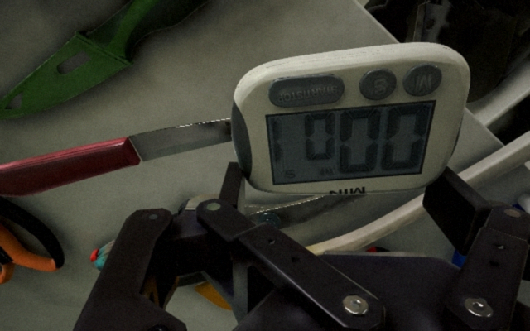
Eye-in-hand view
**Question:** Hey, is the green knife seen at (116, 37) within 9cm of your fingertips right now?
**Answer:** no

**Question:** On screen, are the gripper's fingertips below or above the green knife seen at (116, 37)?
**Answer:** below

